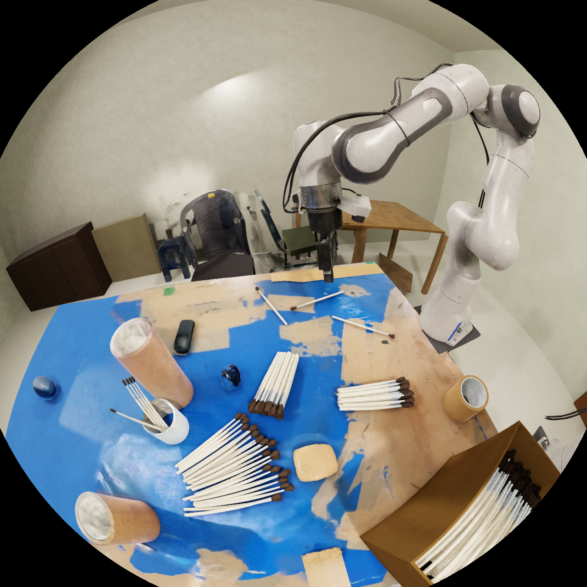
Query: Which is closer to the camera if you compare the point at (451, 270) and the tan tape roll at (454, 405)?
A) the tan tape roll at (454, 405)
B) the point at (451, 270)
Result: A) the tan tape roll at (454, 405)
Query: Give the depth of the black rounded block at (182, 349) relative to the camera.
A) 0.537 metres
B) 0.281 metres
Result: A) 0.537 metres
Query: how far is it the point at (105, 445) to the black rounded block at (182, 349)
A) 1.157 metres
B) 0.635 metres
C) 0.349 metres
D) 2.108 metres
Result: C) 0.349 metres
Query: the point at (398, 122) or the point at (105, 445) nearer to camera
A) the point at (398, 122)
B) the point at (105, 445)
Result: A) the point at (398, 122)
Query: Measure how far the tan tape roll at (454, 405) and the point at (398, 122) are from each other.
A) 0.220 metres
B) 0.354 metres
C) 0.914 metres
D) 0.569 metres
Result: D) 0.569 metres
